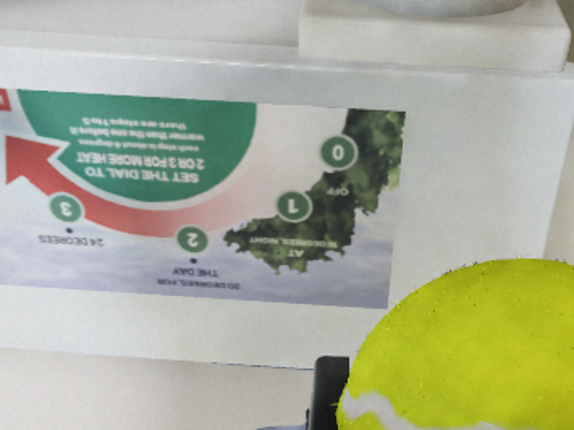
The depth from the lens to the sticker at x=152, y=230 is 26 centimeters.
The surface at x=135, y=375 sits 29 centimeters from the camera.
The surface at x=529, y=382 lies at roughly 10 centimeters from the camera.
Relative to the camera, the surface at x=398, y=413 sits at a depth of 11 centimeters.
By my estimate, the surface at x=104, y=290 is 28 centimeters from the camera.
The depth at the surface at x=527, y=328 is 11 centimeters.
